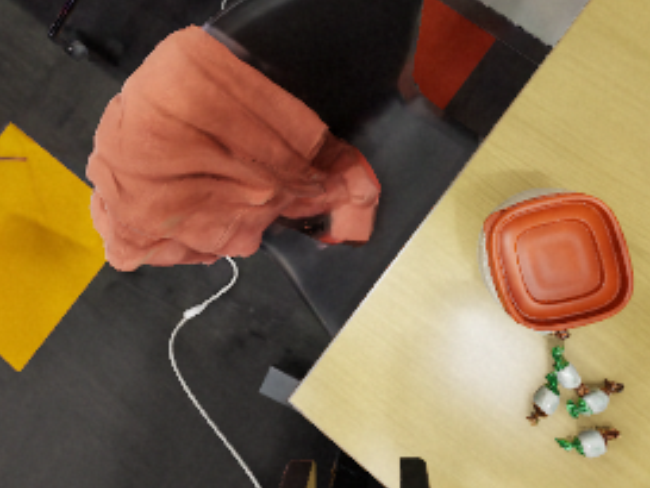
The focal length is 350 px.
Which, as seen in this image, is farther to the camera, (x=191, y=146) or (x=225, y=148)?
(x=225, y=148)

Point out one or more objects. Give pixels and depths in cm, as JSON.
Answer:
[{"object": "coral-red cloth", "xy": [177, 148], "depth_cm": 35.9}]

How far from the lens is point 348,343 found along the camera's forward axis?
1.360 ft

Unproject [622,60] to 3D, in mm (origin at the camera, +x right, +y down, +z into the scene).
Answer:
(328, -205, 320)

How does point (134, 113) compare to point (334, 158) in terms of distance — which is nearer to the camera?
point (134, 113)

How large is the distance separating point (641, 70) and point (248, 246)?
535 millimetres

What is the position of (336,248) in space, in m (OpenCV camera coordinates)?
(0.028, -0.002, 0.693)

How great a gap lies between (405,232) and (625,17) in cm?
44.7

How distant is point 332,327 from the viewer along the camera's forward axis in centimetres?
67.2

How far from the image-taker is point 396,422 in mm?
407

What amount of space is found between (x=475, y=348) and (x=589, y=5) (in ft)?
1.330

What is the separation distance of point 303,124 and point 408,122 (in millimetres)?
293

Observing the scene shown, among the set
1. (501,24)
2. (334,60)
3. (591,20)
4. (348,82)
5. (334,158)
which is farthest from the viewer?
(501,24)

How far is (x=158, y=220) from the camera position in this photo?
0.370m

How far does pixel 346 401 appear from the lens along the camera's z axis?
0.419 m

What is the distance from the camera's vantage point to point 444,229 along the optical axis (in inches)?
14.97

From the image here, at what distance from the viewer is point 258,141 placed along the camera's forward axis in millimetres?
413

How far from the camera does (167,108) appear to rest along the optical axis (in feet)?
1.091
